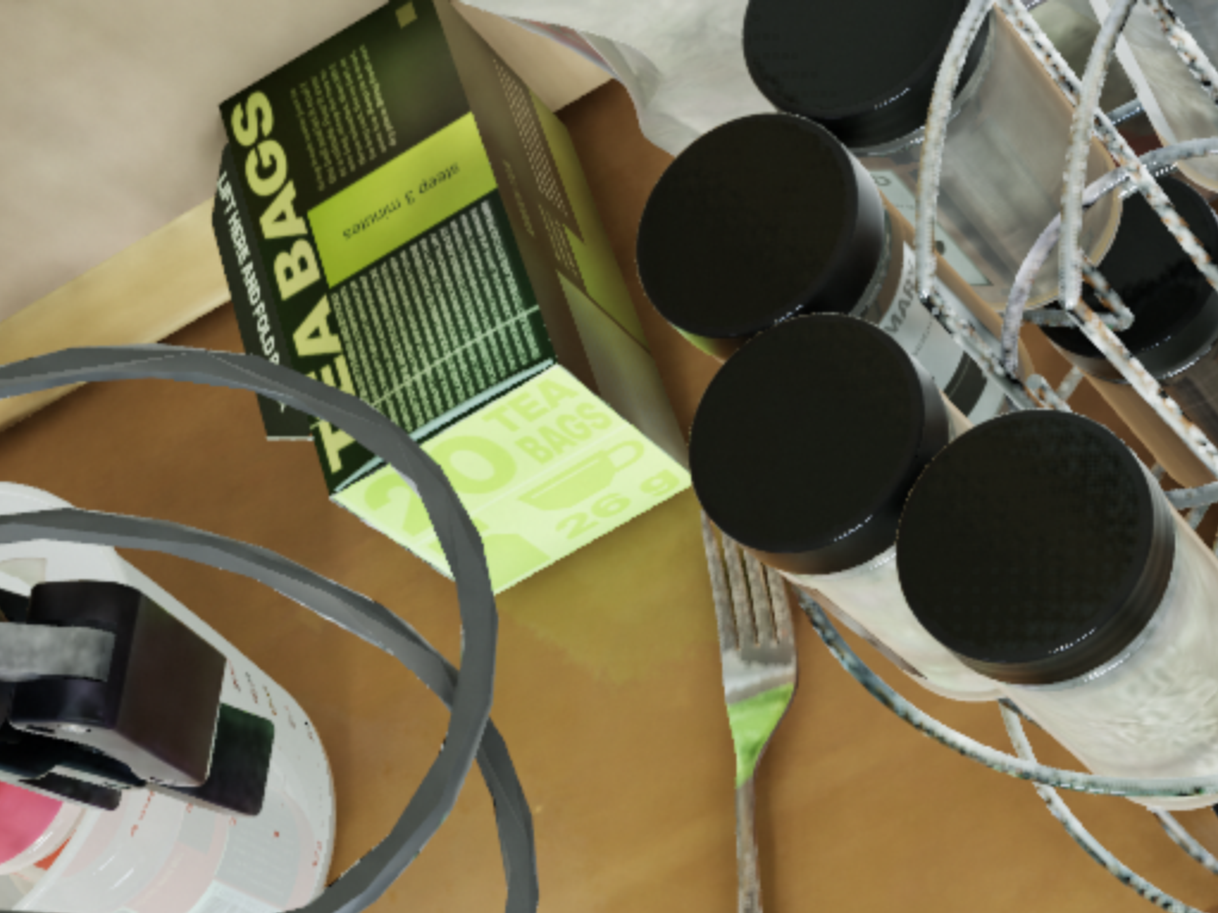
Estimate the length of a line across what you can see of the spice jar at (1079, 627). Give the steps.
True span ≈ 4.3 cm
Opposite edges: (1002, 691), (1196, 532)
Apparent span = √((1196 - 1002)² + (691 - 532)²) = 251 px
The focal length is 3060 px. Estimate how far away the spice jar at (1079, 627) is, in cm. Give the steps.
Depth = focal length · true span / apparent span = 3060 · 4.3 / 251 = 52.4 cm
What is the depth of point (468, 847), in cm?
81.4
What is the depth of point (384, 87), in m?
0.823
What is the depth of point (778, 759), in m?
0.781
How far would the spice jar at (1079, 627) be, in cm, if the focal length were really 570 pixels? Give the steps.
Depth = focal length · true span / apparent span = 570 · 4.3 / 251 = 9.8 cm
